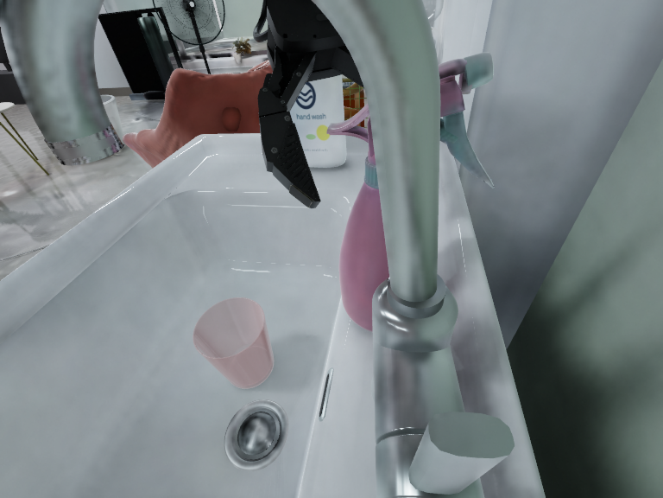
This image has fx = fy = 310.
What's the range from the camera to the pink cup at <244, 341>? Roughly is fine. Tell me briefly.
Its depth is about 16 in.
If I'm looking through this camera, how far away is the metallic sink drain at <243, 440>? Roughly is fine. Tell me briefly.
It's roughly 13 in from the lens.
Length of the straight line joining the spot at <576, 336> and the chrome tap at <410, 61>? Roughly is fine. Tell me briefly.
Best guess: 14 in.
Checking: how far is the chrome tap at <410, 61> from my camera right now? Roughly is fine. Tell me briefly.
3 in from the camera.
